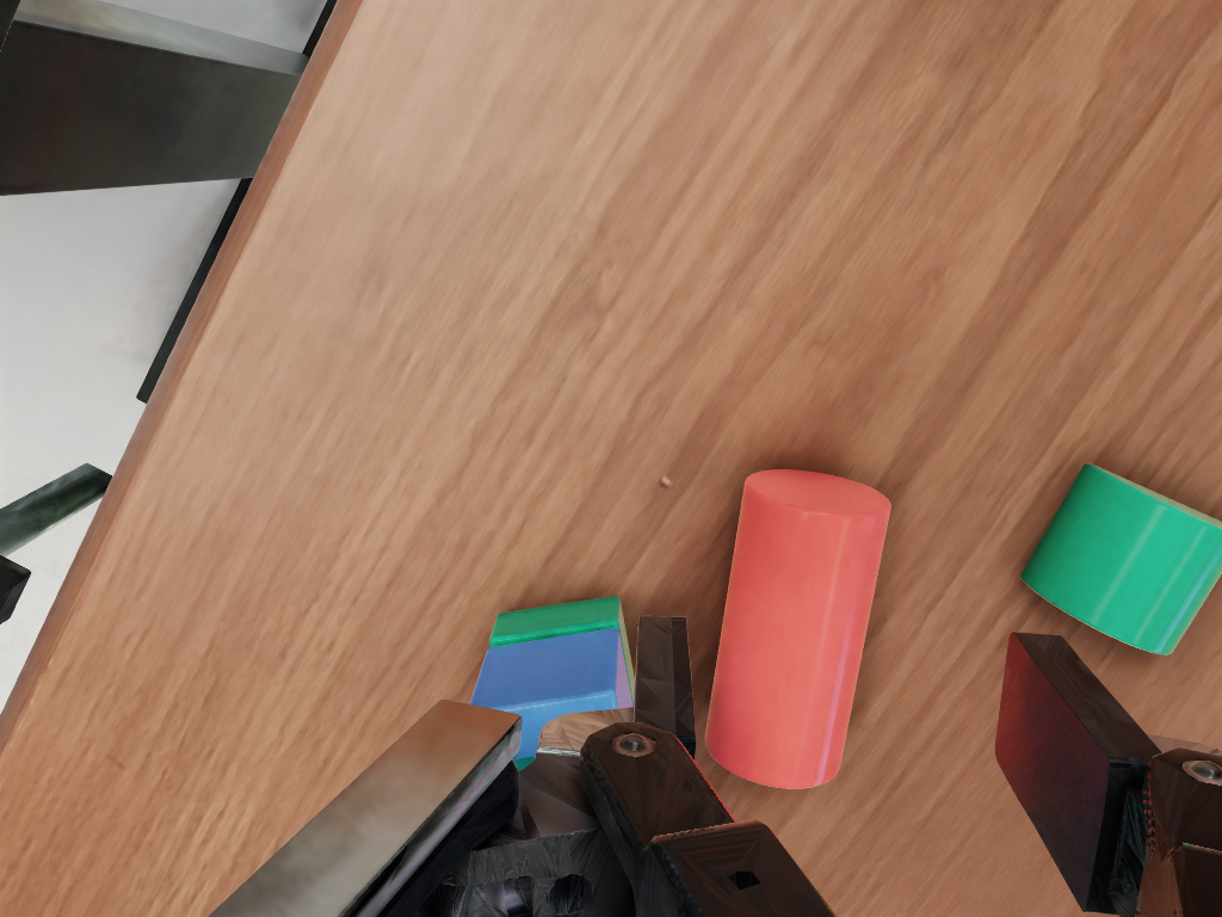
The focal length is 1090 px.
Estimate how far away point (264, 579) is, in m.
0.25
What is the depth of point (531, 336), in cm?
23.3
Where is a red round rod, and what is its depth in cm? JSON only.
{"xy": [807, 637], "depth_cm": 21.6}
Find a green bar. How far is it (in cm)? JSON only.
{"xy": [587, 613], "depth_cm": 23.9}
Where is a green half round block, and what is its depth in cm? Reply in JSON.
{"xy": [1096, 548], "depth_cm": 22.7}
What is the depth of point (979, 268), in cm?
22.6
